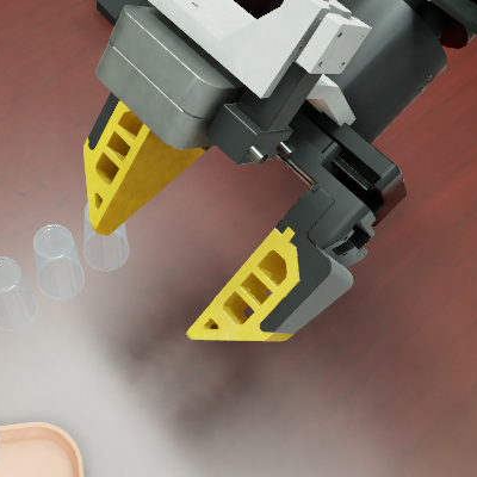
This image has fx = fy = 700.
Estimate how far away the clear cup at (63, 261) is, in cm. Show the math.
Physical size ≈ 2.7 cm
Edge pixels: (35, 264), (79, 260)
Size in the image = √((79 - 35)² + (264 - 260)²) = 44 px
Depth = focal length × physical size / size in the image = 700 × 2.7 / 44 = 43.0 cm
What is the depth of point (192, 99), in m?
0.195
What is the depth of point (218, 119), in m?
0.202
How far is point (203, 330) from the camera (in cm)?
27.5
